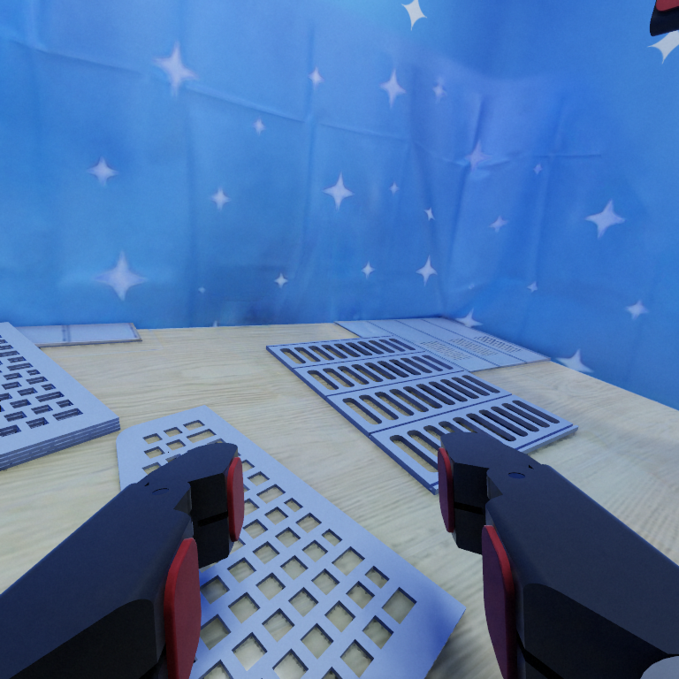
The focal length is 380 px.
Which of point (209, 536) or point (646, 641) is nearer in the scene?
point (646, 641)

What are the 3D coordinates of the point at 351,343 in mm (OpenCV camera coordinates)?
(20, 7, 621)

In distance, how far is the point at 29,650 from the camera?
0.073 m

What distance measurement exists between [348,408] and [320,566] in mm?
196

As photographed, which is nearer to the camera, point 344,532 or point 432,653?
point 432,653

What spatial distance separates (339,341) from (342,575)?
16.48 inches

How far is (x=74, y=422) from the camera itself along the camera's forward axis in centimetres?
30.4

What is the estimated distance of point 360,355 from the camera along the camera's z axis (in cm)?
56.8

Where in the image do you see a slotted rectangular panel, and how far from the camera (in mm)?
(415, 424), 394 mm

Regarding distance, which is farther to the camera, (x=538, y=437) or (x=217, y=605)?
(x=538, y=437)

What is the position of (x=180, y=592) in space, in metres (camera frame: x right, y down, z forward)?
(-0.043, 0.069, 0.102)

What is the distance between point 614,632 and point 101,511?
146 millimetres

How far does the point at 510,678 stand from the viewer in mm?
96

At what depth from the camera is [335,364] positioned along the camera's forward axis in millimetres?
520

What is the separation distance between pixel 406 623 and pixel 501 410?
0.315 m

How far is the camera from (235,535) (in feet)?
0.553

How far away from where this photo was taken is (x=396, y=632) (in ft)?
0.634

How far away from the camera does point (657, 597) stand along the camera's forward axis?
0.256 feet
